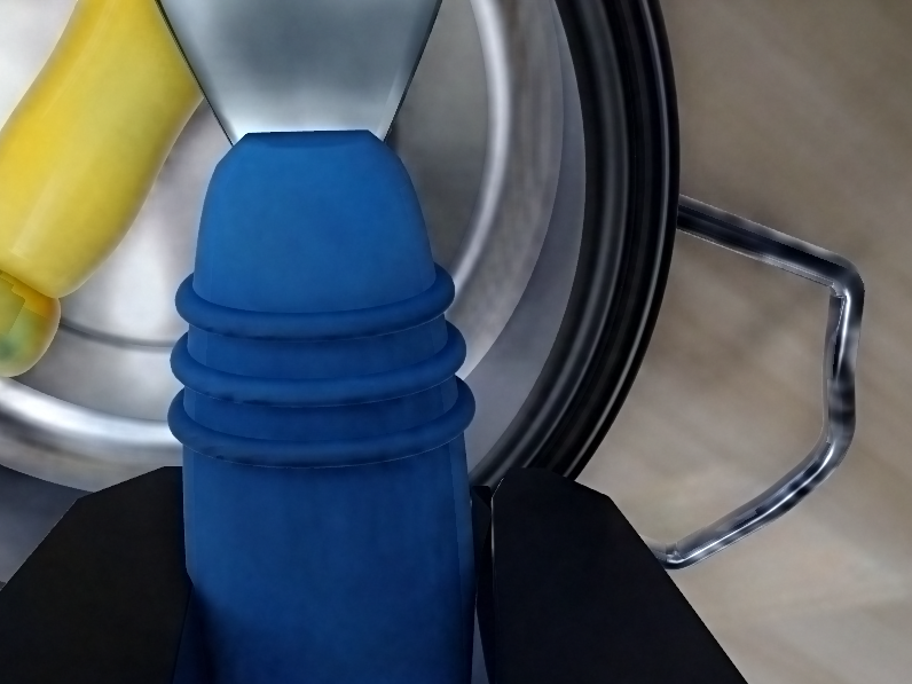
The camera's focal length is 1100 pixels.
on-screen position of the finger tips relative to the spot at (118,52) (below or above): below
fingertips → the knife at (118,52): 4.7 cm
